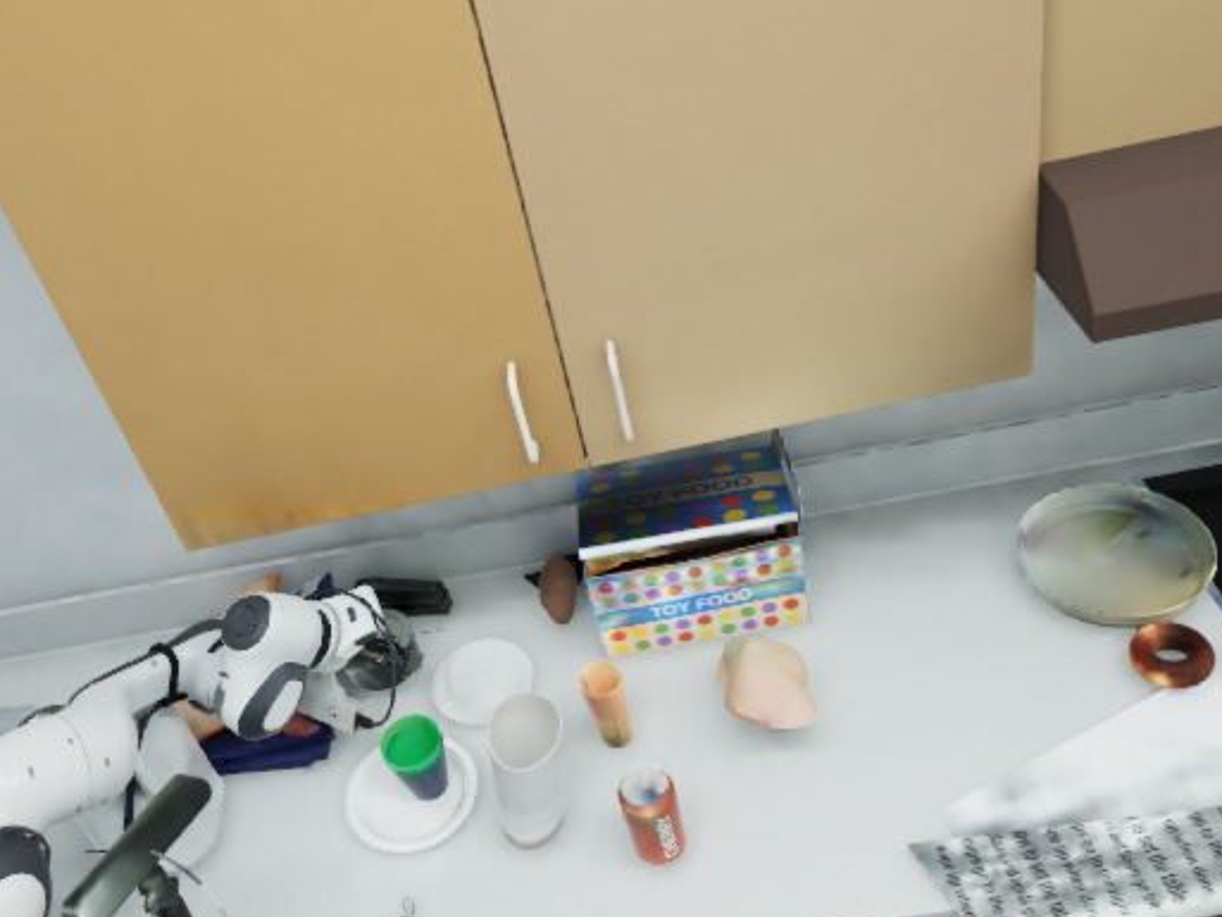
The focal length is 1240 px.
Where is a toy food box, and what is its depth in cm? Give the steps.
Pixel: (722, 575)
Edges: (584, 574), (800, 524)
Apparent size = √((800 − 584)² + (574 − 524)²) = 222 px
Physical size ≈ 28.7 cm
Depth = focal length × physical size ÷ apparent size = 1240 × 28.7 ÷ 222 = 160.3 cm
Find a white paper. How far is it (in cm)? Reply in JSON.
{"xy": [1220, 741], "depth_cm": 141.3}
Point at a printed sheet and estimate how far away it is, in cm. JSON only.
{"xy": [984, 887], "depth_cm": 134.8}
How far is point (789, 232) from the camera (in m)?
1.15
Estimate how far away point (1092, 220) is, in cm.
106.7
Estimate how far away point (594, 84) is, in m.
1.06
